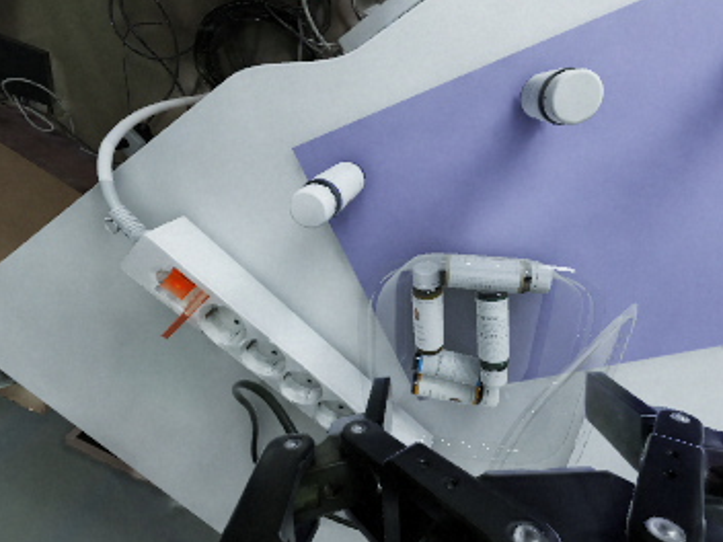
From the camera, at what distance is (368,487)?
0.338 feet

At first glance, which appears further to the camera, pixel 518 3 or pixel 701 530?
pixel 518 3

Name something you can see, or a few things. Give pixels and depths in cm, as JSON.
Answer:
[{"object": "black power cord", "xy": [282, 417], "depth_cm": 25.9}, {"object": "white power strip", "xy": [216, 276], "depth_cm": 29.3}]

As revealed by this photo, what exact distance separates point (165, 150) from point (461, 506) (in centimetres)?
30.3

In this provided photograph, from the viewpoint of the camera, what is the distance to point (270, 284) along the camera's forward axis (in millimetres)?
319

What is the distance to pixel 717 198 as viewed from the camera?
7.29 inches

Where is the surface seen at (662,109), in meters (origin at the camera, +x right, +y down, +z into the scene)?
(0.182, -0.098, 0.175)

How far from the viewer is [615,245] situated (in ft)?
0.713

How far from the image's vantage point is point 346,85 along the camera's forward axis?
22.5 centimetres

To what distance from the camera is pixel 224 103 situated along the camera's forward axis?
254 mm

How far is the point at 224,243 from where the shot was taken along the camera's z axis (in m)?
0.310

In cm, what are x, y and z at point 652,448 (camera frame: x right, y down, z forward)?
(7.4, 4.5, 7.4)

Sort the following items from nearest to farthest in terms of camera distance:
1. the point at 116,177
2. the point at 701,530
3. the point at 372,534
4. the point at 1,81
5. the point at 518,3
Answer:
the point at 701,530 < the point at 372,534 < the point at 518,3 < the point at 116,177 < the point at 1,81

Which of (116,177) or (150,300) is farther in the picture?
(150,300)

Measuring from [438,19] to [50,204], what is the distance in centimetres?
107.7

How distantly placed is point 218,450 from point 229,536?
452 mm

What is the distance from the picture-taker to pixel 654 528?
0.178 ft

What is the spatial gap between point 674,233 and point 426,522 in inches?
9.86
